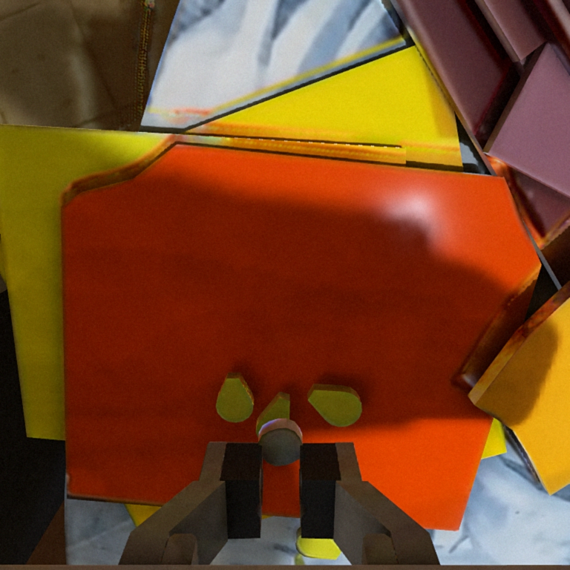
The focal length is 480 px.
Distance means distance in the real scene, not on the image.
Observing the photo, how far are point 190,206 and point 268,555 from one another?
0.15m

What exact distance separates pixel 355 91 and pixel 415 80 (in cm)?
1.8

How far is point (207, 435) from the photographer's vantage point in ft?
0.55

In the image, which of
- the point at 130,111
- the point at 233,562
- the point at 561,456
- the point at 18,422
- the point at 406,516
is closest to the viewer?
the point at 406,516

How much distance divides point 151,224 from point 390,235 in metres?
0.07

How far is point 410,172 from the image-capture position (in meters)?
0.14

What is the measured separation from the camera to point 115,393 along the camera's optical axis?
163 mm

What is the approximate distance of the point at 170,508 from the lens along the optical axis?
0.10m

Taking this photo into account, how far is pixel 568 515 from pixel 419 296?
124 mm

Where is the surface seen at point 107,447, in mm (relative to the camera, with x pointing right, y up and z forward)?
(-62, -57, 170)

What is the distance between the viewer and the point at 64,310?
0.505 ft

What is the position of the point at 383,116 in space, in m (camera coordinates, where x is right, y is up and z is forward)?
(0.029, 0.050, 0.144)

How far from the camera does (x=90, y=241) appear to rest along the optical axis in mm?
147

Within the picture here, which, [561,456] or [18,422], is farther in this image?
[18,422]

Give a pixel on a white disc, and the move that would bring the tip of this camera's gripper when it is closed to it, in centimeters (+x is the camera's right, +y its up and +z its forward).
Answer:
(288, 436), offset (0.2, 0.9, -0.9)

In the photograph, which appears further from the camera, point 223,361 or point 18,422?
point 18,422

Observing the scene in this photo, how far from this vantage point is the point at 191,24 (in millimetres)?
141

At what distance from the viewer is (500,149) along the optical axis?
0.13 meters
